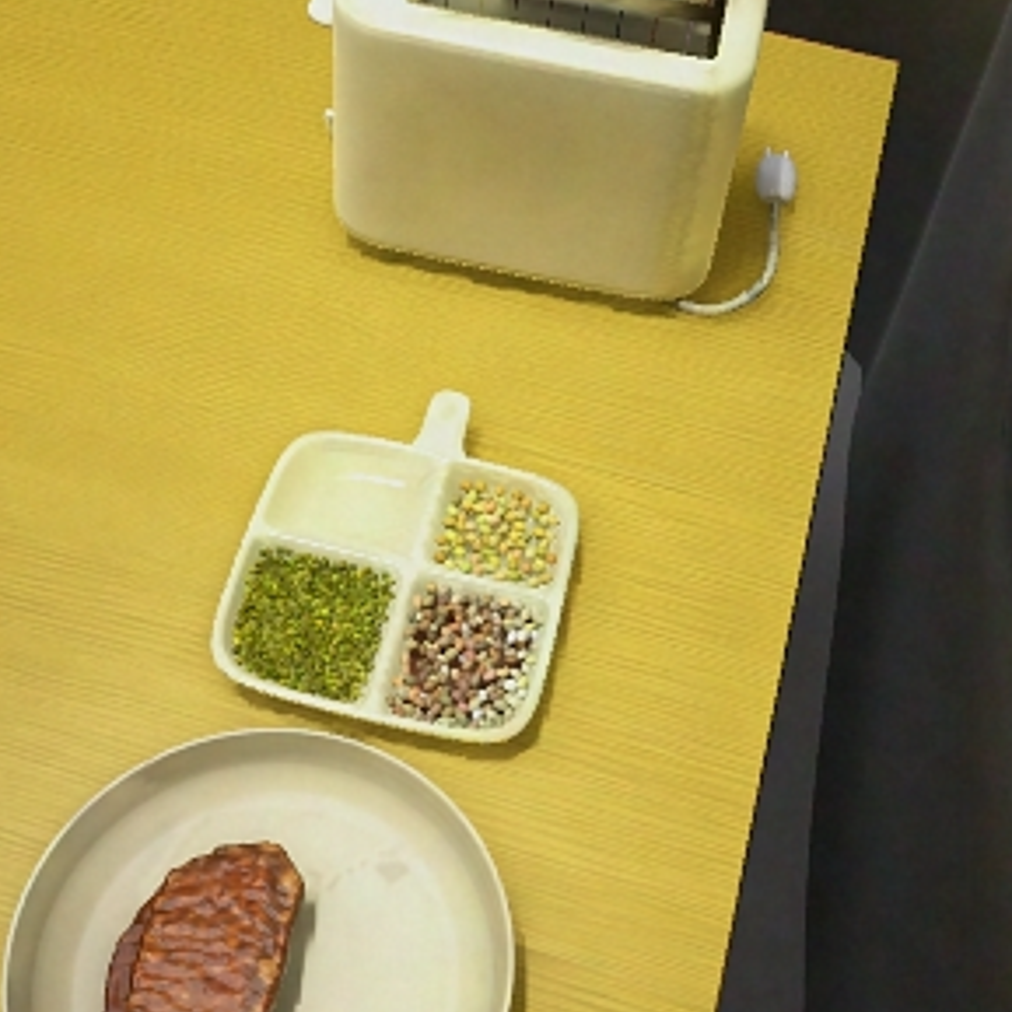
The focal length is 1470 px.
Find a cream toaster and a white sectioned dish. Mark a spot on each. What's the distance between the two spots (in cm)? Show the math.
Cream toaster: at (597, 82), depth ~ 74.9 cm
White sectioned dish: at (407, 506), depth ~ 78.3 cm
Difference in the image plane ~ 23.7 cm
Depth difference = 78.3 - 74.9 = 3.4 cm
Distance = sqrt(difference in the image plane**2 + depth difference**2) = sqrt(23.7**2 + 3.4**2) = 23.9 cm
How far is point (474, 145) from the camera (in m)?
0.80
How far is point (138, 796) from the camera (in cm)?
66.7
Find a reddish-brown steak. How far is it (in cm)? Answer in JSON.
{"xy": [190, 964], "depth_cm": 61.0}
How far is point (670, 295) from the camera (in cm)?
86.3
